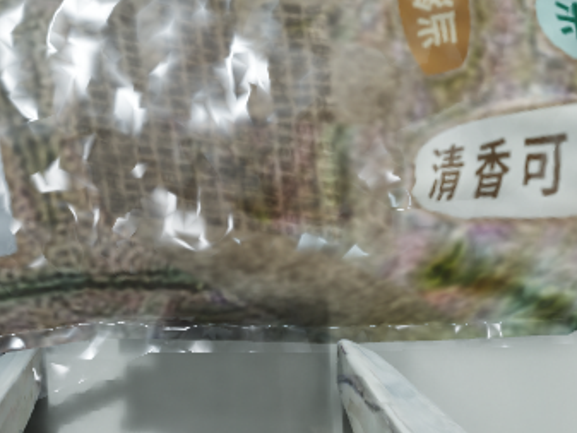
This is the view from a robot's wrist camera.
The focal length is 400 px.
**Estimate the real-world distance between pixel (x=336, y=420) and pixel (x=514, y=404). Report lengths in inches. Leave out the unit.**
2.0

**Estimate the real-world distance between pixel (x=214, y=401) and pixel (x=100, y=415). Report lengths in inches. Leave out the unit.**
1.2

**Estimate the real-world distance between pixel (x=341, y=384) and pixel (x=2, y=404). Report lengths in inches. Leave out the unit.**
3.3

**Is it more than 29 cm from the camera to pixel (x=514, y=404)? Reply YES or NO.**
NO

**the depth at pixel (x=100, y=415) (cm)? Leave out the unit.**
10.0

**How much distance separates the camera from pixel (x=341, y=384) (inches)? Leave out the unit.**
4.5

